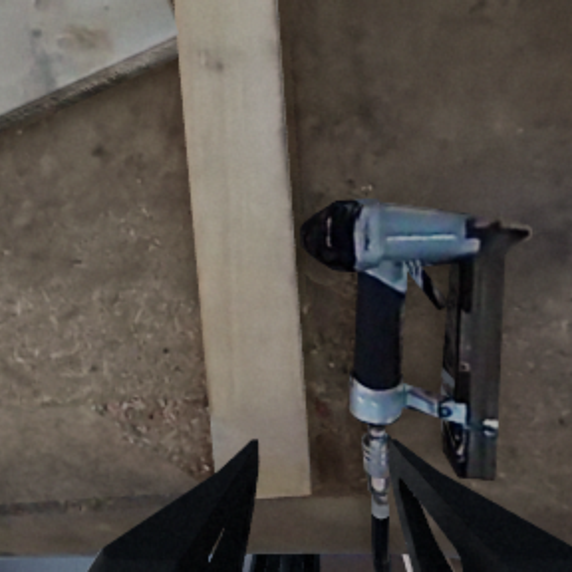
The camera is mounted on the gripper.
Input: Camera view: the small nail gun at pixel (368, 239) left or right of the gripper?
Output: For the small nail gun at pixel (368, 239), it's right.
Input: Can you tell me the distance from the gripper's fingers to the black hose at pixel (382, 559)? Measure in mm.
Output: Around 204 millimeters, I'd say.
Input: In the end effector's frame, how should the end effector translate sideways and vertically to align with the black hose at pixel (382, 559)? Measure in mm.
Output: In gripper coordinates, pointing the fingers straight at the black hose at pixel (382, 559) calls for a shift of 54 millimeters right and 177 millimeters down.
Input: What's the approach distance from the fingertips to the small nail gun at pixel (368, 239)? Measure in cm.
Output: 9.0 centimeters.
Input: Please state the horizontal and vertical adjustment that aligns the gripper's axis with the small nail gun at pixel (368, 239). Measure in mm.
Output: Aligning the claw with the small nail gun at pixel (368, 239) in the gripper frame takes 33 millimeters right and 88 millimeters up.
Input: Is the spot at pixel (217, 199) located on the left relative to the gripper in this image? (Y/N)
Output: Y
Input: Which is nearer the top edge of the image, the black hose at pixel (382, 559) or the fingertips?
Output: The fingertips are closer to the top edge than the black hose at pixel (382, 559).
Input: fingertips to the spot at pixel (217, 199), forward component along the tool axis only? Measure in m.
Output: 0.130 meters forward.
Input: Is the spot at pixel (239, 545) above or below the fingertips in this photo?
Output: The spot at pixel (239, 545) appears below the fingertips in the photo.
